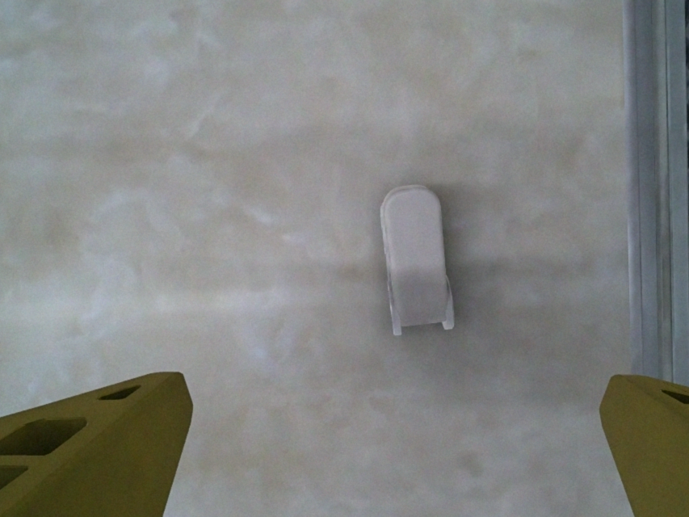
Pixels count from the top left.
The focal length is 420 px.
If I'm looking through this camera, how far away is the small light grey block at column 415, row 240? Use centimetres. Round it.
~17 centimetres

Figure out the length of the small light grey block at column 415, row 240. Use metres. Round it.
~0.06 metres

